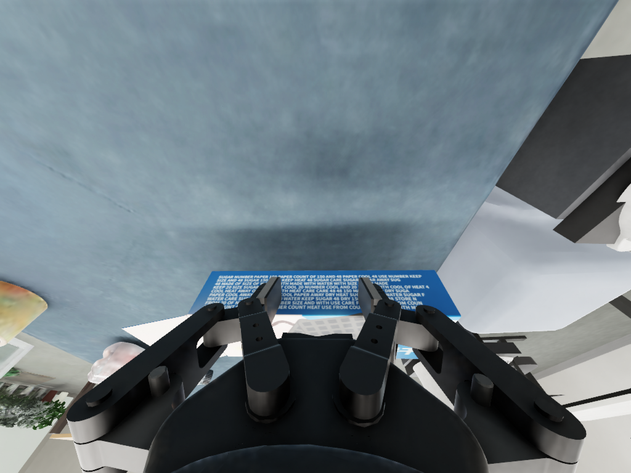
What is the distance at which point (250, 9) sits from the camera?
0.354 ft

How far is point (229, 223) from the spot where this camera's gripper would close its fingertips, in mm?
124

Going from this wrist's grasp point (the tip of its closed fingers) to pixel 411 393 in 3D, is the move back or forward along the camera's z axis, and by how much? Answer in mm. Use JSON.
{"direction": "back", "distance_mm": 94}

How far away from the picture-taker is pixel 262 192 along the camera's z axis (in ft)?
0.593

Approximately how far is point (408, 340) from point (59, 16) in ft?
0.877

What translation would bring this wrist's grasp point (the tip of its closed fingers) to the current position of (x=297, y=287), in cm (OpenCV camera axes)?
(-1.9, 0.2, 1.3)

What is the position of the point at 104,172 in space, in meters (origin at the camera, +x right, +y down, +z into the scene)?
(-0.186, -0.056, 0.165)

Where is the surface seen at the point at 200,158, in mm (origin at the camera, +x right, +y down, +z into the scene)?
(-98, -67, 159)

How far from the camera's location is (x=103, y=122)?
0.463 ft

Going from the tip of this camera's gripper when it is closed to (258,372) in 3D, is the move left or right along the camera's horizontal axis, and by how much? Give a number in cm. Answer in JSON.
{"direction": "left", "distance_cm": 2.0}

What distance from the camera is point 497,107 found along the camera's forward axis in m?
0.142

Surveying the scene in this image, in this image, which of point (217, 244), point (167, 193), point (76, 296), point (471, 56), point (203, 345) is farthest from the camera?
point (76, 296)

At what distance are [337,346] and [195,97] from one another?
0.181 meters

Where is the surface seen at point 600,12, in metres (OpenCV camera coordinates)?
(0.171, -0.135, 0.112)

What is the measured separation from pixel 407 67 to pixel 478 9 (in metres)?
0.043

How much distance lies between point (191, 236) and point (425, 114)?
25.3cm

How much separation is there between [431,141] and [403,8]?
85 mm

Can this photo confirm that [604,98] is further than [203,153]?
Yes

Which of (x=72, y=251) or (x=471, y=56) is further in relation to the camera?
(x=72, y=251)

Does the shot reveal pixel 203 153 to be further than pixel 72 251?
No

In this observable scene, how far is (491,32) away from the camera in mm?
117

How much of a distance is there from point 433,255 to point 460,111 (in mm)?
162

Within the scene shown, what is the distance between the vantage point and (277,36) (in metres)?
0.115

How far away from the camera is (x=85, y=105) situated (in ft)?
0.440

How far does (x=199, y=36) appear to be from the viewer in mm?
114

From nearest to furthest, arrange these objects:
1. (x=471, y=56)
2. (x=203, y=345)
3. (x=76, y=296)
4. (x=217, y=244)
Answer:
(x=203, y=345)
(x=471, y=56)
(x=217, y=244)
(x=76, y=296)

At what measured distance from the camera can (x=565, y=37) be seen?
4.67 inches
